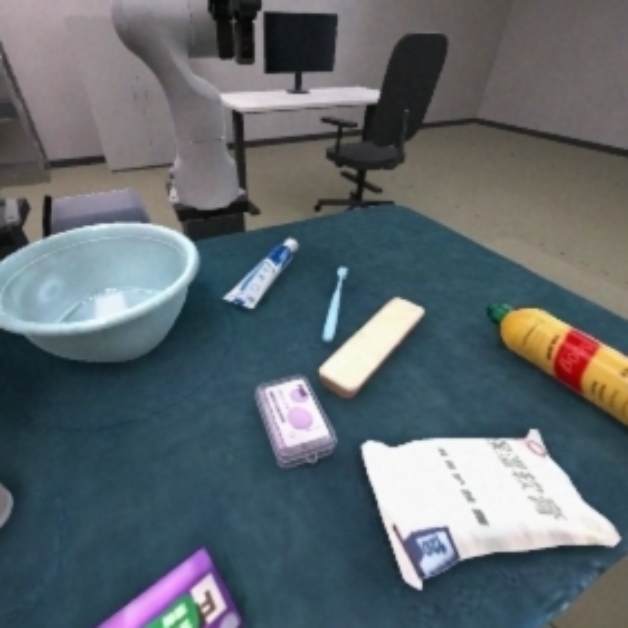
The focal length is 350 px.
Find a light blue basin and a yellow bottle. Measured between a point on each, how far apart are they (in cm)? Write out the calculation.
Light blue basin: at (59, 289), depth ≈ 52.7 cm
Yellow bottle: at (602, 372), depth ≈ 38.0 cm
Offset across the image ≈ 69.9 cm
Depth offset = 52.7 - 38.0 = 14.7 cm
Straight-line distance = √(offset across the image² + depth offset²) = √(69.9² + 14.7²) = 71.4 cm
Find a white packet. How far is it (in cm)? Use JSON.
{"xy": [477, 490], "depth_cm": 30.1}
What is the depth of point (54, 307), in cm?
51.4
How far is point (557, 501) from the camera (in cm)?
30.3
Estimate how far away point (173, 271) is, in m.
0.556
